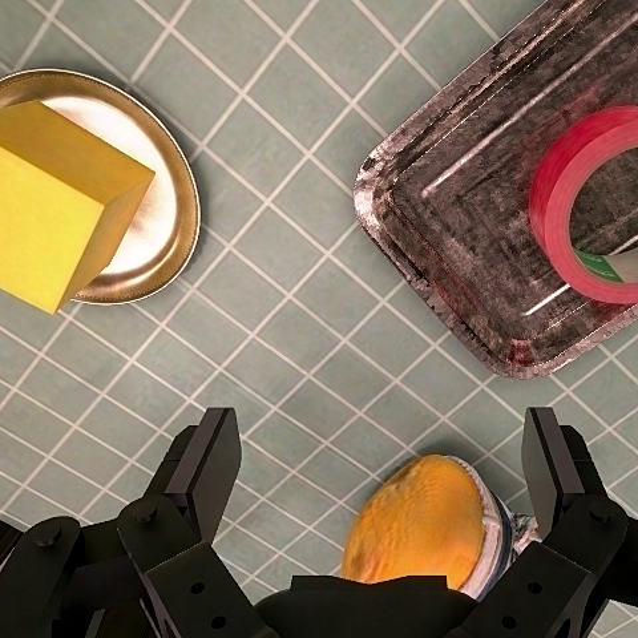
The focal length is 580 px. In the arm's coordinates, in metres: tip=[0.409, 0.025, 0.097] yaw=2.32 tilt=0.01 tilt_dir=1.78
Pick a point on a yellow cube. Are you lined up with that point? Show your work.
Yellow cube: pixel (45, 239)
Spot straight below the gripper: (390, 228)
Error right in the image ≈ -0.168 m
Error up in the image ≈ 0.013 m
Image right, in the arm's axes = (cos(yaw), sin(yaw)) = (cos(2.32), sin(2.32)) = (-0.681, 0.732)
Image up, in the arm's axes = (-sin(yaw), cos(yaw)) = (-0.732, -0.681)
Move = error right · image right + error up · image up = -0.168 · (-0.681, 0.732) + 0.013 · (-0.732, -0.681) = (0.105, -0.132) m
New position = tip + move = (0.409, 0.025) + (0.105, -0.132) = (0.514, -0.107) m
Distance to move = √(0.105² + (-0.132)²) = 0.169 m
Lined up (within 0.02 m)? 0.169 ≥ 0.02, so no
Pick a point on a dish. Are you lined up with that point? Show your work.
Dish: pixel (161, 231)
Spot straight below the gripper: (390, 228)
Error right in the image ≈ -0.141 m
Error up in the image ≈ -0.008 m
Image right, in the arm's axes = (cos(yaw), sin(yaw)) = (cos(2.32), sin(2.32)) = (-0.681, 0.732)
Image up, in the arm's axes = (-sin(yaw), cos(yaw)) = (-0.732, -0.681)
Move = error right · image right + error up · image up = -0.141 · (-0.681, 0.732) + (-0.008) · (-0.732, -0.681) = (0.102, -0.098) m
New position = tip + move = (0.409, 0.025) + (0.102, -0.098) = (0.511, -0.073) m
Distance to move = √(0.102² + (-0.098)²) = 0.141 m
Lined up (within 0.02 m)? 0.141 ≥ 0.02, so no
